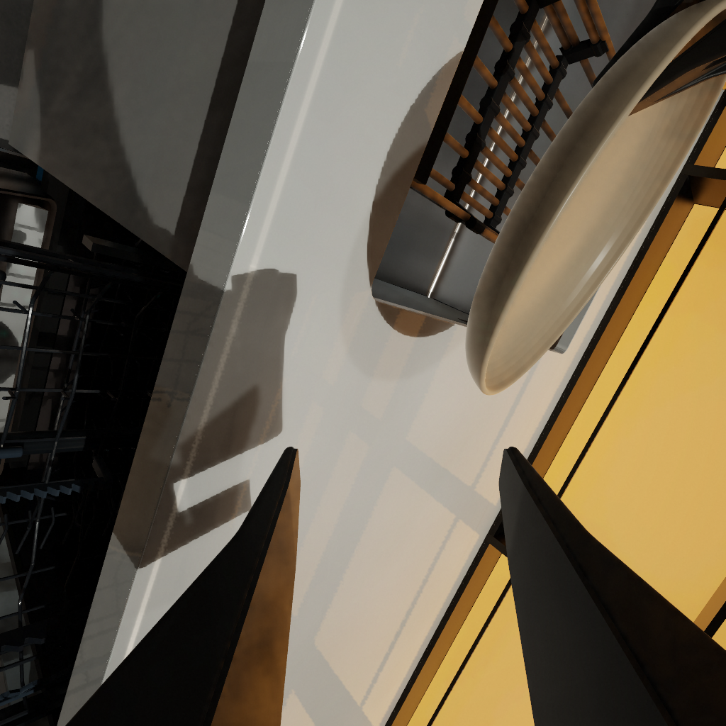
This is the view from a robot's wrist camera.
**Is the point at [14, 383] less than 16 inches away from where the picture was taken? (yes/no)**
No

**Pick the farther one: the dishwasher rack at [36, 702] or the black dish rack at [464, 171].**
dishwasher rack

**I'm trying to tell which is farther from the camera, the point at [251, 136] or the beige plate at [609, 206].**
beige plate at [609, 206]

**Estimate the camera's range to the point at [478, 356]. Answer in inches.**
7.5

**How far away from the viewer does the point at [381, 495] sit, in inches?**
16.0

